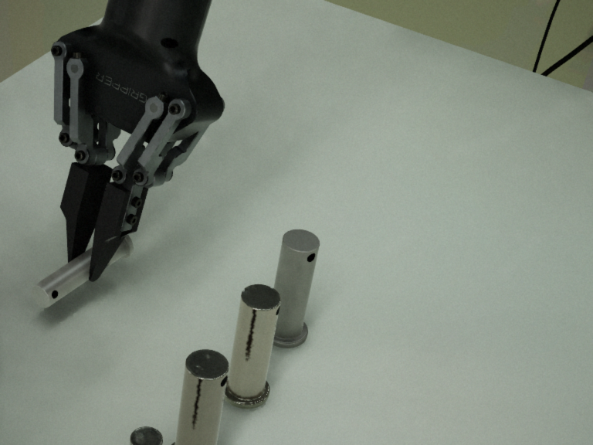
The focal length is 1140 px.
In the depth comparison of the silver metal pin near column 252, row 338 and pixel column 47, row 59, the closer one is the silver metal pin near column 252, row 338.
The extra depth of pixel column 504, row 251 over the thick pin near column 293, row 272 is 0.13m.
From where the picture was taken, the thin pin near column 49, row 292 is about 0.59m away.
The actual distance between the silver metal pin near column 252, row 338 and the thick pin near column 293, row 272 is close to 0.05m.
A straight line from the thin pin near column 49, row 292 to pixel column 272, row 14 would be 0.43m long.
